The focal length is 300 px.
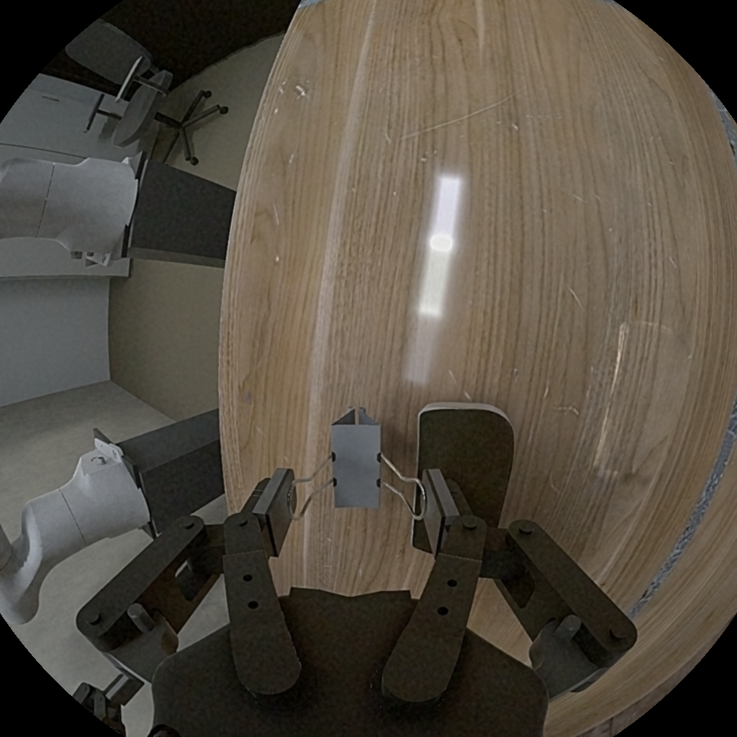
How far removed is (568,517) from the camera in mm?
176

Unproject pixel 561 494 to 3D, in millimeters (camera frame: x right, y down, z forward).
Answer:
(140, 91, 177)

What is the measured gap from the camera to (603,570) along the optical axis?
0.545ft

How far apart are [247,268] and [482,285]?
19.1cm

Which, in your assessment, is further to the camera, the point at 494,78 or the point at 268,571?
the point at 494,78

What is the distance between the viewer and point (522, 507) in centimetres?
18.9

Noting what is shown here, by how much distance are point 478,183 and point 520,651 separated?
44.7 centimetres

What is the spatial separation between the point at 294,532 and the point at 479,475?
0.659 feet

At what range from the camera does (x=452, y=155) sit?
170 mm

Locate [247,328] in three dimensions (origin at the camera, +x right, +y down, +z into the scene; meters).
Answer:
(-0.105, -0.035, 0.249)

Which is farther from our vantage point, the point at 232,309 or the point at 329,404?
the point at 232,309

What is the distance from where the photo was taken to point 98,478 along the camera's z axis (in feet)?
1.13

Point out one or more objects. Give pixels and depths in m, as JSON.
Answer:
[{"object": "grey paper clamp", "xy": [353, 473], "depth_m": 0.154}]

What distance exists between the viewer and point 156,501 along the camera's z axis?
0.42 m

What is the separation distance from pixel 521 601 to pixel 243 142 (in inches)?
73.13

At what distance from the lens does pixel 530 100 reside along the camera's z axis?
13.9 centimetres

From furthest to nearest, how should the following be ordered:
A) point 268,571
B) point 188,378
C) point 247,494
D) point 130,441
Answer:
point 188,378
point 130,441
point 247,494
point 268,571

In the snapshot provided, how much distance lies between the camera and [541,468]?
0.593 feet
